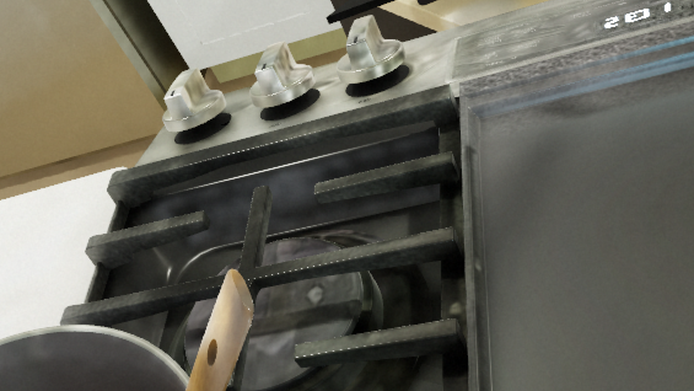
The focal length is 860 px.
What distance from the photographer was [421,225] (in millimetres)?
556

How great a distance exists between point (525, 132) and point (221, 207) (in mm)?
225

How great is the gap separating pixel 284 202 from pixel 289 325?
0.127 meters

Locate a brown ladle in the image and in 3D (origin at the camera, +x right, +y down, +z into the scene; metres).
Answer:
[235,295], at (-0.031, 0.027, 0.235)

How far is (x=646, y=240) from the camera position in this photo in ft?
1.361

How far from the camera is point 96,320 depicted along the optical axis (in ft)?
1.706

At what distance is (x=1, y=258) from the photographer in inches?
25.79

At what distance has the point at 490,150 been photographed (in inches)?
19.62

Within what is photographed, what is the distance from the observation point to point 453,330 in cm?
40.8

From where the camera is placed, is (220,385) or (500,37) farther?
(500,37)

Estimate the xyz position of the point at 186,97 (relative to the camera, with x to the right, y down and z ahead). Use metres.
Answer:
(-0.121, -0.073, 0.649)

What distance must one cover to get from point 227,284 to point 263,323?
265 millimetres

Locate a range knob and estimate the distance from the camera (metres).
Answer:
(194, 94), 0.664 metres

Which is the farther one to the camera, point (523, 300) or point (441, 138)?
point (441, 138)

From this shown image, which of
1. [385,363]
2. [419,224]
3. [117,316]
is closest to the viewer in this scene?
[385,363]

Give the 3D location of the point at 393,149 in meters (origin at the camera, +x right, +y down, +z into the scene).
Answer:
(0.030, -0.030, 0.569)

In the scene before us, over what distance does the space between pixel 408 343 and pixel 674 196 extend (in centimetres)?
14.8

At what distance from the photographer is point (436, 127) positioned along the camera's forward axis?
1.809 ft

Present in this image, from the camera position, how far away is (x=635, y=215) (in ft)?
1.402
